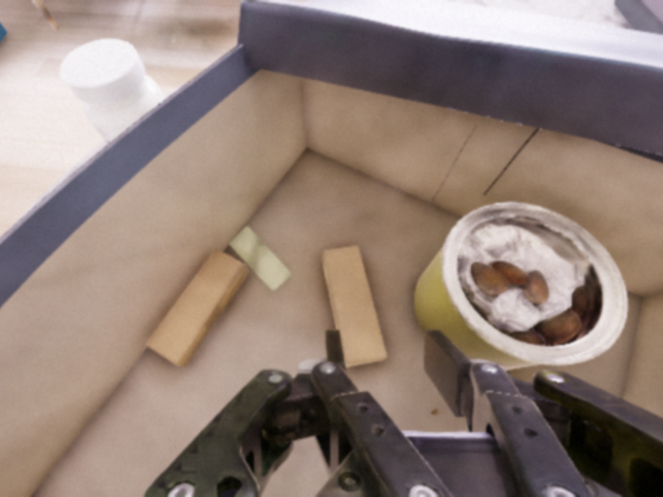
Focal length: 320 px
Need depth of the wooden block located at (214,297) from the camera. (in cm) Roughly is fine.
21 cm
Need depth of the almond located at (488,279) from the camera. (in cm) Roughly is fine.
18 cm
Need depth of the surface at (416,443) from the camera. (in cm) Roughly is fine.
8 cm
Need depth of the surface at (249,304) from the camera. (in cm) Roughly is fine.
22 cm
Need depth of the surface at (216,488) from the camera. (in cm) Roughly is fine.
7 cm
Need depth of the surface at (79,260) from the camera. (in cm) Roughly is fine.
14 cm
